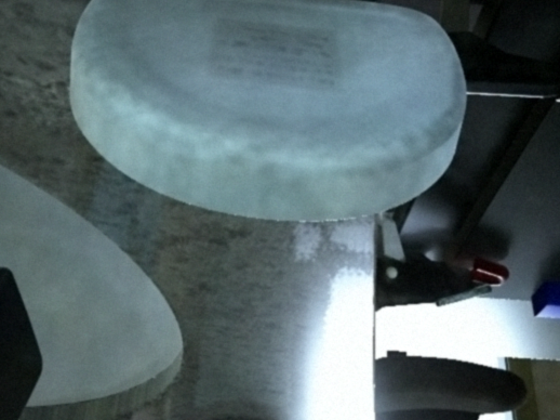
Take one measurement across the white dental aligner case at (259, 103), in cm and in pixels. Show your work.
Actual size ≈ 6.9 cm
Edges: (70, 82), (461, 126)
Size in pixels = √((461 − 70)² + (126 − 82)²) = 393 px
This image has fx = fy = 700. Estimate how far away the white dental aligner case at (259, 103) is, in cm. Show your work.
Depth = focal length × actual size ÷ size in pixels = 700 × 6.9 ÷ 393 = 12.3 cm
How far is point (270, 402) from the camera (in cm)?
45.8
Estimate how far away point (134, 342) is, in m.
0.493
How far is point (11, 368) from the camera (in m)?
0.097
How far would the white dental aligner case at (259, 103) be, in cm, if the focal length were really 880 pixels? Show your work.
Depth = focal length × actual size ÷ size in pixels = 880 × 6.9 ÷ 393 = 15.5 cm
